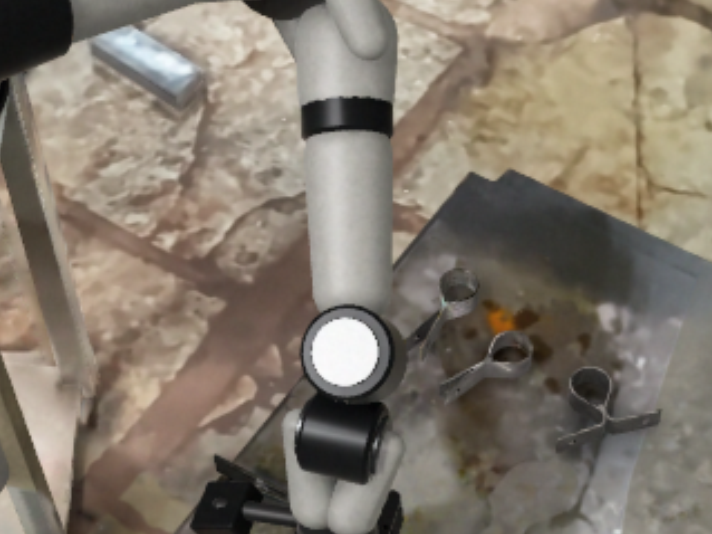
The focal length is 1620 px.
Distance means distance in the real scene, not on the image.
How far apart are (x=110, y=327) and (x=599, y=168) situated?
0.826m

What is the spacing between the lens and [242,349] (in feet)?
8.021

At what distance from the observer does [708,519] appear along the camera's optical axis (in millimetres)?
1386

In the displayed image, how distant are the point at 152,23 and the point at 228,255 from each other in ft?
1.816

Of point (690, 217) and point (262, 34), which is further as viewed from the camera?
point (262, 34)

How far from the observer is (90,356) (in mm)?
2362

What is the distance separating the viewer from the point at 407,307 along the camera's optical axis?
153.0 cm

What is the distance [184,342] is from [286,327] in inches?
6.20

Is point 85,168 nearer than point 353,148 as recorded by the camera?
No

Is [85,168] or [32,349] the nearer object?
[32,349]

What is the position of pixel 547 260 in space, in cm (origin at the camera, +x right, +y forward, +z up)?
(18.4, 155.8, 0.7)

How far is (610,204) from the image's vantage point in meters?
2.590

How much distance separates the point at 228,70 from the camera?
280.1 cm

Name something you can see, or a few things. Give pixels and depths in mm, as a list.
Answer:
- small grey metal block (117, 45): 2800 mm
- grey metal loop fitting (507, 340): 1491 mm

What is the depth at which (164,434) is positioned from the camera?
235.9 centimetres

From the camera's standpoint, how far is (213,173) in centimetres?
266.0

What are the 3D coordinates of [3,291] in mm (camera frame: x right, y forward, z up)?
(-553, 2527, -39)

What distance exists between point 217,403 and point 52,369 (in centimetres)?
25.0
